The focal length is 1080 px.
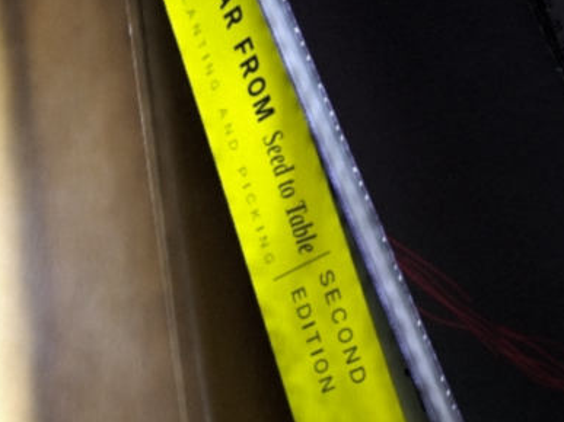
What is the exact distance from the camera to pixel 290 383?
0.26m

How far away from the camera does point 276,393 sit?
266 mm

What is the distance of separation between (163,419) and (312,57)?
0.306 feet

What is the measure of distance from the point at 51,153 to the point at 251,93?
0.09m

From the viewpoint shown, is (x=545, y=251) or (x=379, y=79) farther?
(x=545, y=251)

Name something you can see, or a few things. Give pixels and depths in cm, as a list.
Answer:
- spiral notebook (526, 214): 29.9 cm

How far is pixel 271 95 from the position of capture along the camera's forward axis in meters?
0.26

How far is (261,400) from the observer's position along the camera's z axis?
0.26 metres

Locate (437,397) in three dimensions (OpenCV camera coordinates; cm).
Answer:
(3.4, 4.1, 23.8)

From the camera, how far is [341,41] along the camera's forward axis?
0.862ft

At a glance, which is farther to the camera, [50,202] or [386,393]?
[50,202]

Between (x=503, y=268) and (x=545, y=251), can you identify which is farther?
(x=545, y=251)

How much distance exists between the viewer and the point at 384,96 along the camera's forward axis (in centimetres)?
26.7

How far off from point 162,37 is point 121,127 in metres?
0.03

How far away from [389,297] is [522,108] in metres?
0.11

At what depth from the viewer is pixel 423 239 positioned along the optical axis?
0.831 feet

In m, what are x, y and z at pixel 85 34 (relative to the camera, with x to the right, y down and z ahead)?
(-0.058, -0.052, 0.316)

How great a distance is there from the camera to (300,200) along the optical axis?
255 millimetres
